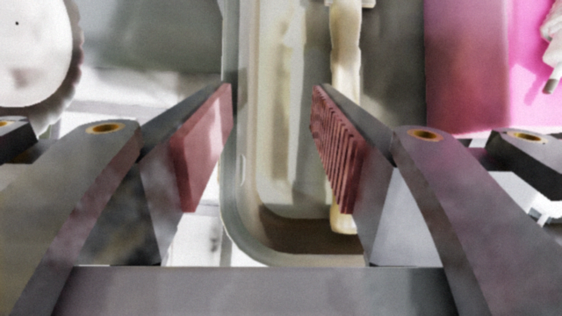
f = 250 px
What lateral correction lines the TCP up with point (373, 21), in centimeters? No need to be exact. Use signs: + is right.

8

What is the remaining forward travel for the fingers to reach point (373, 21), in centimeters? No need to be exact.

12

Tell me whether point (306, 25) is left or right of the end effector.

right

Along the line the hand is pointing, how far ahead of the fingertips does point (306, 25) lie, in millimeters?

113

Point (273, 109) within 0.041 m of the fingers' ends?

No.

